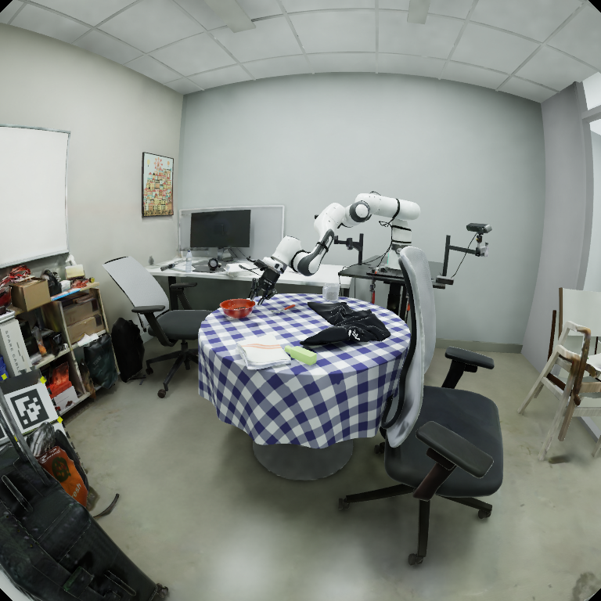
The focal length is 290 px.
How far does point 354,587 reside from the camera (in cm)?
65.5

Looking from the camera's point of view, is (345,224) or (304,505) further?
(345,224)

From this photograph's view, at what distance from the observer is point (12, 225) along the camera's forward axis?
109.9 centimetres

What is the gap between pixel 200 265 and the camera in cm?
247.4

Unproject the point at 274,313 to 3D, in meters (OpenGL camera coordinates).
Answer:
(-0.123, -0.060, -1.338)

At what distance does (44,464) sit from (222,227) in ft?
7.83

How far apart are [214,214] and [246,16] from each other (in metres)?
1.84

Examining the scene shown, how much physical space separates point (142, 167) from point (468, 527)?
344.2 cm

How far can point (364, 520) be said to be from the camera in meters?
0.96

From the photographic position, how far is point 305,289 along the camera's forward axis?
281.9 cm

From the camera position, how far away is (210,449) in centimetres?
136.5

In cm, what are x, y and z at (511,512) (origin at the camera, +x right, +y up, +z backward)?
(100.5, -101.2, -83.0)

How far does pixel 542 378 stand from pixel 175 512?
2.18 m

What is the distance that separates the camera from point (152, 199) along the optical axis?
7.957ft

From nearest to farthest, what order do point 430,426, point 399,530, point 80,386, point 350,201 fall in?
point 430,426 < point 399,530 < point 80,386 < point 350,201

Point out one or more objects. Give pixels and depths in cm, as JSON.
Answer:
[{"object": "black bag", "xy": [130, 346], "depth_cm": 182.5}, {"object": "stacked chairs", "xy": [566, 385], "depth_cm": 102.8}, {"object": "desk chair", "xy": [152, 307], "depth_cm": 166.1}, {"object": "office chair", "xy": [460, 443], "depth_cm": 61.0}, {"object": "red bowl", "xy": [243, 314], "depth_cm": 123.7}, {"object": "wooden chair", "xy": [572, 323], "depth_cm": 109.4}]

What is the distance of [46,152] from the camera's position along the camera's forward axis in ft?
3.97

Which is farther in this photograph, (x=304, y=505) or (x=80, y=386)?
(x=80, y=386)
